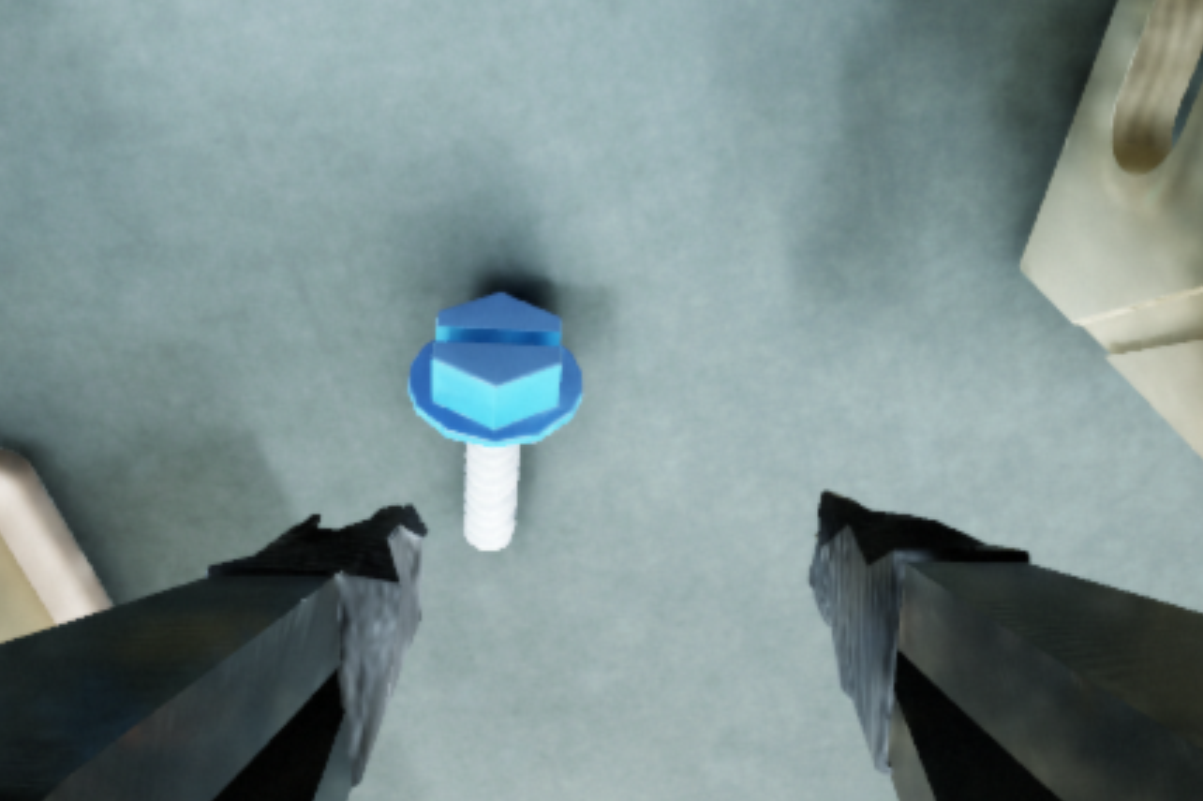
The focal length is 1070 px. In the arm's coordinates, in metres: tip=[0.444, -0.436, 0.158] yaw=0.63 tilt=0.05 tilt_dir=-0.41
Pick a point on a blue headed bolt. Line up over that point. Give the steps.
Blue headed bolt: at (501, 397)
Spot straight below the gripper: (599, 244)
Offset right in the image ≈ -0.019 m
Offset up in the image ≈ -0.017 m
Image right, in the arm's axes = (cos(yaw), sin(yaw)) = (cos(0.63), sin(0.63)) = (0.808, 0.589)
Image up, in the arm's axes = (-sin(yaw), cos(yaw)) = (-0.589, 0.808)
Move = offset right · image right + offset up · image up = -0.019 · (0.808, 0.589) + (-0.017) · (-0.589, 0.808) = (-0.005, -0.025) m
Target = tip + move = (0.444, -0.436) + (-0.005, -0.025) = (0.439, -0.461) m
Distance to move = √((-0.005)² + (-0.025)²) = 0.025 m
Lined up already (within 0.02 m)? 0.025 ≥ 0.02, so no
